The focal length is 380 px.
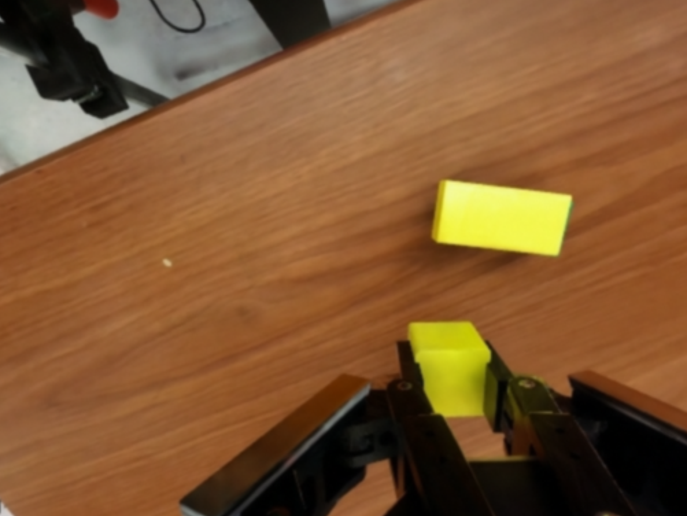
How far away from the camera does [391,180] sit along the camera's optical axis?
0.216m

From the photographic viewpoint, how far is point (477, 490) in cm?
7.0

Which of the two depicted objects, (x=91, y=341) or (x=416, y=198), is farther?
(x=91, y=341)

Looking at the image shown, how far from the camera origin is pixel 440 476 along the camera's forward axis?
0.243 feet

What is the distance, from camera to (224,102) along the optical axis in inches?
8.46

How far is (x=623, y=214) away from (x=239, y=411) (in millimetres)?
269

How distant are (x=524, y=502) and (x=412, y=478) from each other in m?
0.029

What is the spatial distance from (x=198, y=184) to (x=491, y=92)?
0.169 metres

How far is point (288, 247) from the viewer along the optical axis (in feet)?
0.747

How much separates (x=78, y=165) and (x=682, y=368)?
38.8 cm

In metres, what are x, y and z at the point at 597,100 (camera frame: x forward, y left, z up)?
(0.199, -0.141, 0.086)

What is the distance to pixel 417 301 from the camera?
8.98 inches

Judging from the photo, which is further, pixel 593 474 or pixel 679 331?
pixel 679 331

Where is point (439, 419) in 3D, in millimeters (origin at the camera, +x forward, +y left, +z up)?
(93, -25, -42)

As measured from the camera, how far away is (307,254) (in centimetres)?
22.8

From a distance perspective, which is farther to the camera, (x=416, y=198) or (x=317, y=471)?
(x=416, y=198)

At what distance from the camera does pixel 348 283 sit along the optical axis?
22.9 centimetres
